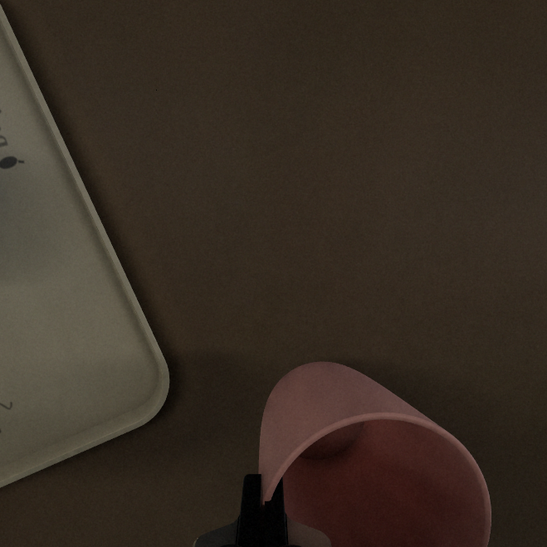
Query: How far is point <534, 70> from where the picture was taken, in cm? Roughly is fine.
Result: Somewhere near 29 centimeters.
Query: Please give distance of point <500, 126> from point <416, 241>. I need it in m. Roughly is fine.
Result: Looks like 0.10 meters.
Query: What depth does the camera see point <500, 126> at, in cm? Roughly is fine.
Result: It's roughly 29 centimeters from the lens.
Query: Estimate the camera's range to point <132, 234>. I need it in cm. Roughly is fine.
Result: Around 27 centimeters.
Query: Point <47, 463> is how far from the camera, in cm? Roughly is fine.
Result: Roughly 26 centimeters from the viewpoint.
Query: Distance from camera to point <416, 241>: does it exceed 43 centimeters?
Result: No
